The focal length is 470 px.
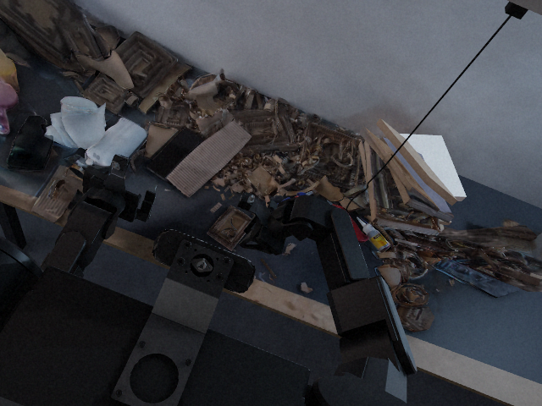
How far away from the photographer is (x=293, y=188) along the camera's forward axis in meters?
1.200

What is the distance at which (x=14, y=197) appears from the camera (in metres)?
0.984

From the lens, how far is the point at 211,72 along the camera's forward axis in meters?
1.353

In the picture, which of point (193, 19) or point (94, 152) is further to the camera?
point (193, 19)

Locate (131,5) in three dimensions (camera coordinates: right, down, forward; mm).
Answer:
(-375, -533, 1250)

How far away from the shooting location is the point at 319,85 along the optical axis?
50.65 inches

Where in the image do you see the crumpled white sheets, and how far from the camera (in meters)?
(69,130), 1.071 meters

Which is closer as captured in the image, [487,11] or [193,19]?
[487,11]

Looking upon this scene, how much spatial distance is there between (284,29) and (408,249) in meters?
0.641

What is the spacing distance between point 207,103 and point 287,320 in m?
0.899

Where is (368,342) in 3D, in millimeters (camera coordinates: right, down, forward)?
(162, 232, 772)

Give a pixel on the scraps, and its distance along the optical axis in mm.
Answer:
(472, 249), 1250 mm

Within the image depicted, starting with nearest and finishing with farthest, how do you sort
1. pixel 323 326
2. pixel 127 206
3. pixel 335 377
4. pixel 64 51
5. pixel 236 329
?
pixel 335 377, pixel 127 206, pixel 323 326, pixel 64 51, pixel 236 329

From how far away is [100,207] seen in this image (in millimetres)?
864

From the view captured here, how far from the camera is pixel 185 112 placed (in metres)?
1.233

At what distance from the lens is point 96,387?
0.375 m

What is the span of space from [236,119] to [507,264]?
0.817 m

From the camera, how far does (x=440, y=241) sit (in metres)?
1.232

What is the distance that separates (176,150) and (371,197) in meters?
0.488
